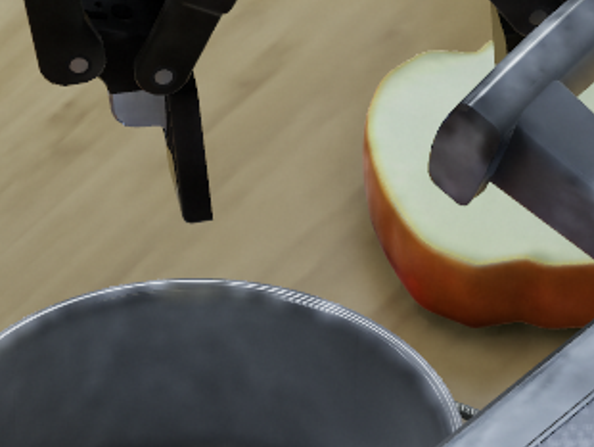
| the spot at <12, 208> observed depth | 115.2 centimeters. |
| depth reading for the spot at <219, 131> | 118.0 centimeters. |
| the spot at <223, 396> depth (from camera) | 105.5 centimeters. |
| the spot at <228, 248> distance from viewpoint | 113.9 centimeters. |
